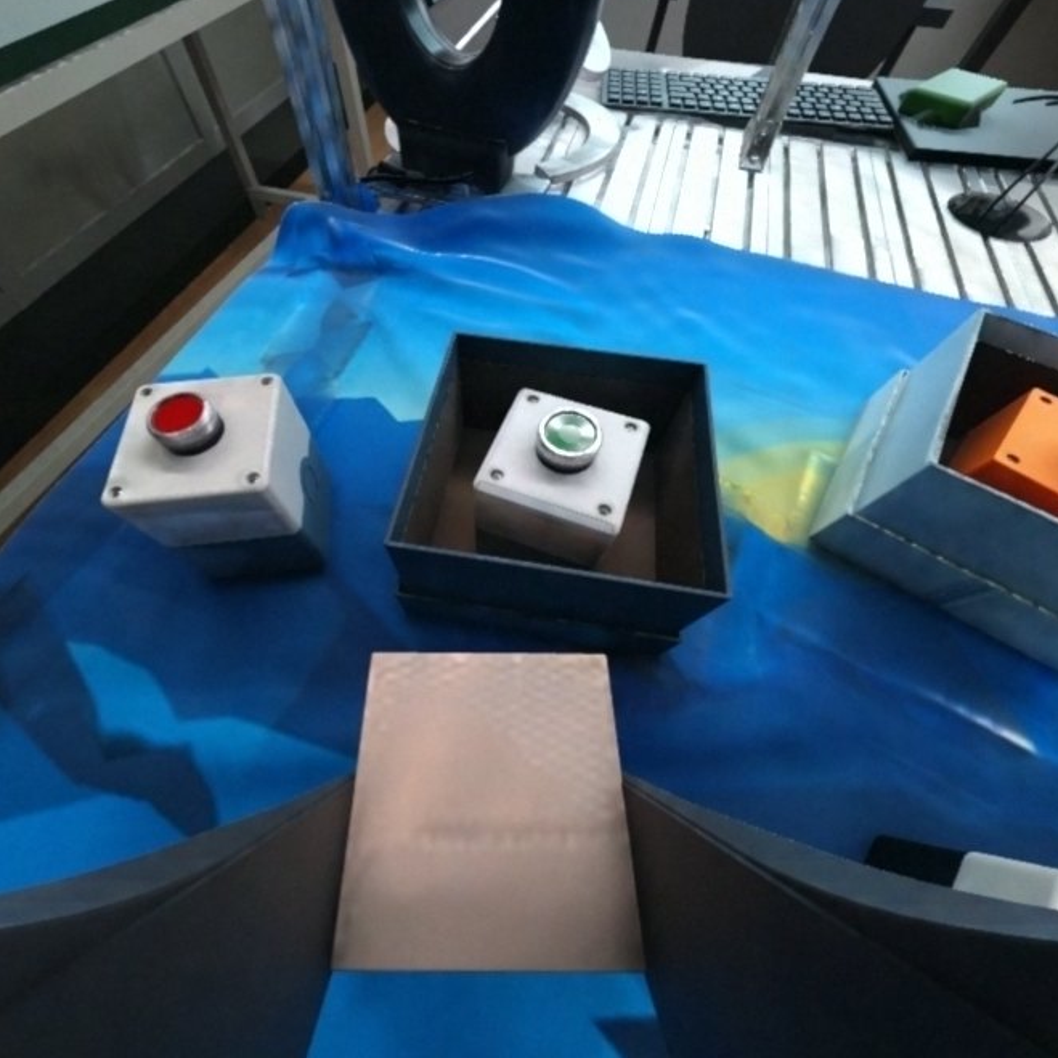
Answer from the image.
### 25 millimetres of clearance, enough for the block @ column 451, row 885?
no

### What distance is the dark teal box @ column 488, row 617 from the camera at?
That's 21.6 centimetres.

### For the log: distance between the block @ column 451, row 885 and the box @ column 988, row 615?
Roughly 32.9 centimetres.

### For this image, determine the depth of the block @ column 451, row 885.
It's 7.8 centimetres away.

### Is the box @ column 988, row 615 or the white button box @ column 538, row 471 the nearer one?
Pretty sure it's the white button box.

